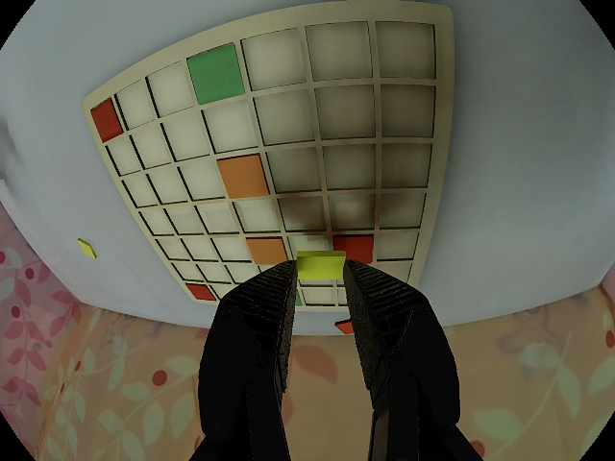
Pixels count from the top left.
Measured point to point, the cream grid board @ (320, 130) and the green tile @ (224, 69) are 5.5 cm apart.
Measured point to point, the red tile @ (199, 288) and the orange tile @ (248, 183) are 13.6 cm apart.
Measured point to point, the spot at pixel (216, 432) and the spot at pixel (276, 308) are 5.0 cm apart.
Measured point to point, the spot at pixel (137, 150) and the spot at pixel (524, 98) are 22.8 cm apart.
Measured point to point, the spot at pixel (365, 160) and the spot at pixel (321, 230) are 5.3 cm apart.
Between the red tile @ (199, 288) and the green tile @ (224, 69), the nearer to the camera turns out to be the green tile.
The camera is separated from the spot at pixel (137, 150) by 12.6 cm.
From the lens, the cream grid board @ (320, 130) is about 11.1 cm away.
